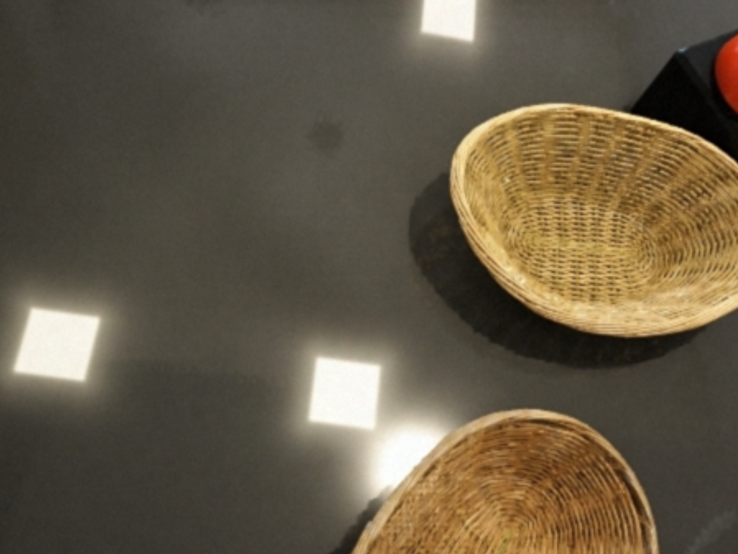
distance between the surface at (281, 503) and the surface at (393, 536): 3 in
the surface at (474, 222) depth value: 19 in
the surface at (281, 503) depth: 18 in
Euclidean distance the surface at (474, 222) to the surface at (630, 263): 6 in
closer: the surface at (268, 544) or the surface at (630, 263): the surface at (268, 544)
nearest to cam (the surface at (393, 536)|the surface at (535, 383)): the surface at (393, 536)
